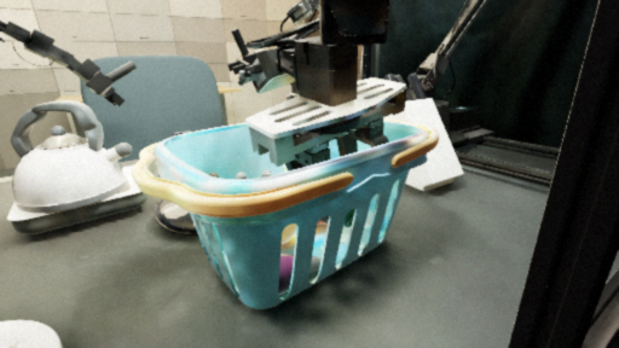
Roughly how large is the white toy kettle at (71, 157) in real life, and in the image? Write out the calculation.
Physical size ≈ 13.7 cm
Edge pixels: (70, 100), (73, 208)
Size in the image = √((73 - 70)² + (208 - 100)²) = 108 px
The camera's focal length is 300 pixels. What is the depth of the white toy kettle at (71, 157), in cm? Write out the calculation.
Distance from the camera = focal length · physical size / size in the image = 300 · 13.7 / 108 = 38.1 cm
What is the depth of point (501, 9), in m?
0.74
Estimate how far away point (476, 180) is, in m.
0.51
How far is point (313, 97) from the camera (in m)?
0.25
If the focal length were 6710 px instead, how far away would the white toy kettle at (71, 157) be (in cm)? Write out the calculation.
Distance from the camera = focal length · physical size / size in the image = 6710 · 13.7 / 108 = 851.2 cm
